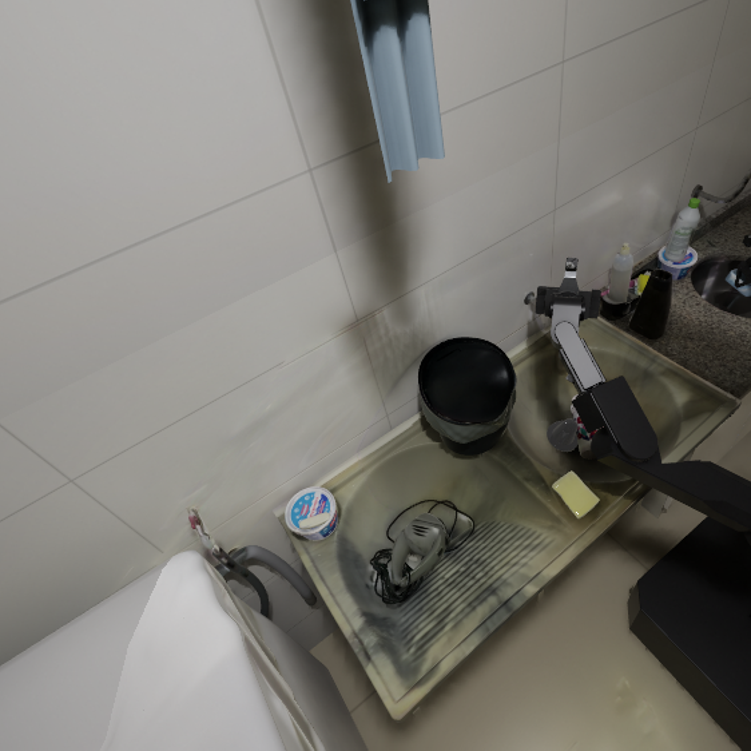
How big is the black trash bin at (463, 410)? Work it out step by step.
Actual span ≈ 31.1 cm
Opposite edges: (467, 336), (467, 455)
Span in the image = 455 − 336 = 119 px
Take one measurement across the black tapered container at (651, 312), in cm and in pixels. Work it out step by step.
Actual span ≈ 20.5 cm
Opposite edges: (643, 336), (665, 271)
Span in the image = √((665 − 643)² + (336 − 271)²) = 69 px
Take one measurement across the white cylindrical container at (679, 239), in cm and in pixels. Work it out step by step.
Actual span ≈ 18.3 cm
Opposite edges: (671, 261), (692, 208)
Span in the image = √((692 − 671)² + (261 − 208)²) = 57 px
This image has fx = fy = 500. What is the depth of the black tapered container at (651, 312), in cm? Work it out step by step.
Depth = focal length × actual span / span in the image = 500 × 20.5 / 69 = 148.6 cm
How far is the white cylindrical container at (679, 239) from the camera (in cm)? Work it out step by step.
Depth = focal length × actual span / span in the image = 500 × 18.3 / 57 = 160.5 cm
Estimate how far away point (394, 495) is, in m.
1.39
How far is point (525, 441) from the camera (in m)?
1.47
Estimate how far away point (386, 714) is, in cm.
164.3
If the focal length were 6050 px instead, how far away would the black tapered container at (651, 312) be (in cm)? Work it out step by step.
Depth = focal length × actual span / span in the image = 6050 × 20.5 / 69 = 1797.5 cm
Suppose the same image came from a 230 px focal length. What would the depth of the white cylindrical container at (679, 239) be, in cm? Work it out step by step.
Depth = focal length × actual span / span in the image = 230 × 18.3 / 57 = 73.8 cm
